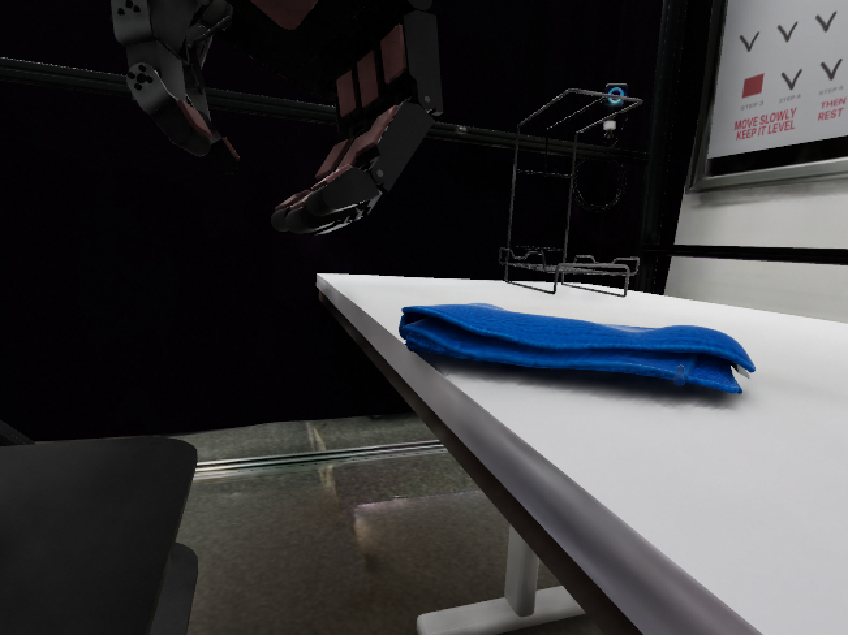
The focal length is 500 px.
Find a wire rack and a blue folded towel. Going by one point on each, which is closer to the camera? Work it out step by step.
Wire rack: pixel (581, 91), depth: about 64.1 cm
Blue folded towel: pixel (516, 337), depth: about 21.9 cm
Compare the depths: 21.9 < 64.1
Answer: blue folded towel
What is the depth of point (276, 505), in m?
1.254
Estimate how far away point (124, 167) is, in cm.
149.6
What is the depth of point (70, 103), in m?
1.441
